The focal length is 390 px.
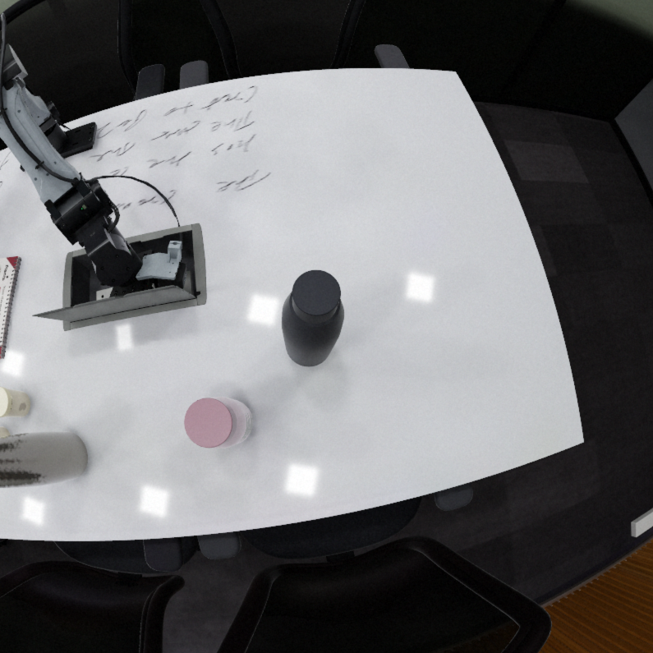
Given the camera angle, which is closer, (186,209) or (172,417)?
(172,417)

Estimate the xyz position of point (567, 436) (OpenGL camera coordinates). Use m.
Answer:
(0.451, -0.199, -0.603)

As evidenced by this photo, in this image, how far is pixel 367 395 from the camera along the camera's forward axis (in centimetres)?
59.6

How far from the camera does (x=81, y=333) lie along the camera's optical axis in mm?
582

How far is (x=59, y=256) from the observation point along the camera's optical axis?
612mm

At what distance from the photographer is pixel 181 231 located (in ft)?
2.085

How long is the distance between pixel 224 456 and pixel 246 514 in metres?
0.098

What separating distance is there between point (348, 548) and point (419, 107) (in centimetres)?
100.6

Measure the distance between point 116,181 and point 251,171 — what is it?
27.8cm

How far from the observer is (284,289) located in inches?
24.66

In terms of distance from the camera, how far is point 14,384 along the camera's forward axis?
1.798 feet

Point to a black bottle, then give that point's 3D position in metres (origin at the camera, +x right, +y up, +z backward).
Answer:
(316,346), at (-0.011, -0.022, -0.436)

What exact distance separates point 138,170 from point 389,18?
1.243 meters

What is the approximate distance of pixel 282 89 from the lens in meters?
0.736

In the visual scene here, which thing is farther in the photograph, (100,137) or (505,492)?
(505,492)

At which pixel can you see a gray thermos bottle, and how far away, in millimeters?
(27,456), 380 millimeters

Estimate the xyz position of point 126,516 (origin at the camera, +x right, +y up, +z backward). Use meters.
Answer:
(-0.327, -0.305, -0.518)

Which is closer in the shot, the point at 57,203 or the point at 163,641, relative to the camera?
the point at 57,203

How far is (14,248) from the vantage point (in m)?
0.609
